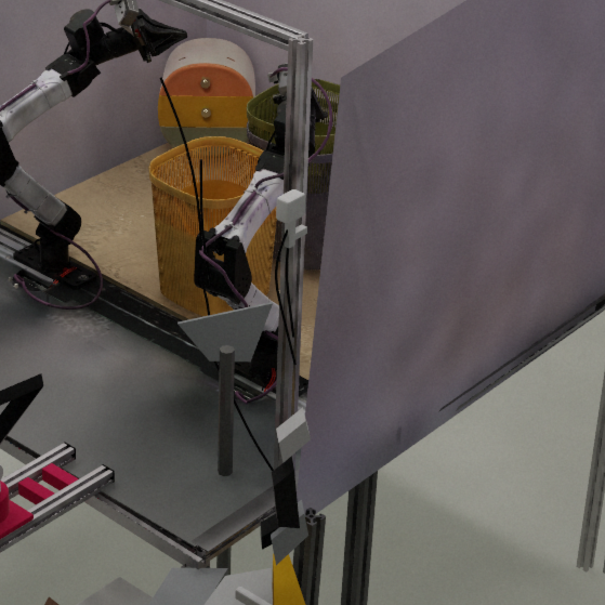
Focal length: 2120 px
**Question:** Need depth of point (383, 27) from the camera.
**Answer:** approximately 4.78 metres

**Question:** Relative to the camera, is point (231, 423) farther off than point (74, 250)?
**Answer:** no

**Question:** Compute the depth of point (246, 74) in camera coordinates.
**Answer:** approximately 4.98 metres

**Question:** Depth of point (331, 201) from the viewer?
**Answer:** approximately 3.66 metres

**Question:** distance from point (331, 201) to point (231, 423)?
**Answer:** approximately 0.51 metres

**Question:** Give me the depth of point (581, 91).
**Answer:** approximately 4.18 metres

**Question:** How far is point (456, 330) from me, looking through this camera?
**Answer:** approximately 4.14 metres

